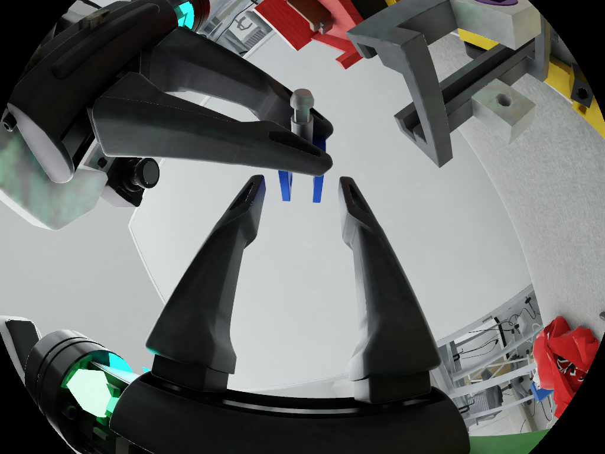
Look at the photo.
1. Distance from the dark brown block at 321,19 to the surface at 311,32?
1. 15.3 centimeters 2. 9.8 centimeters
2. 9.8 centimeters
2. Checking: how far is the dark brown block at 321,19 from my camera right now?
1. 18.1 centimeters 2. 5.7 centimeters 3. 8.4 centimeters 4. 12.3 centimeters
4. 12.3 centimeters
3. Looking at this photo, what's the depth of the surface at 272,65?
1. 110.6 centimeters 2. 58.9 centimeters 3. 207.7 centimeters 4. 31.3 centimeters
2. 58.9 centimeters
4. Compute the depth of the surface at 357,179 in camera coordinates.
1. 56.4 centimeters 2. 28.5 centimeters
1. 56.4 centimeters
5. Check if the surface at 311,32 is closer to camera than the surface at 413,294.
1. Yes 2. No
2. No
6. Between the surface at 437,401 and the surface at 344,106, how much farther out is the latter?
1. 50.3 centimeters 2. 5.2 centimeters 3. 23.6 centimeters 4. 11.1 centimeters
1. 50.3 centimeters
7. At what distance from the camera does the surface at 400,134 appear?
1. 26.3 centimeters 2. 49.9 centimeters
2. 49.9 centimeters
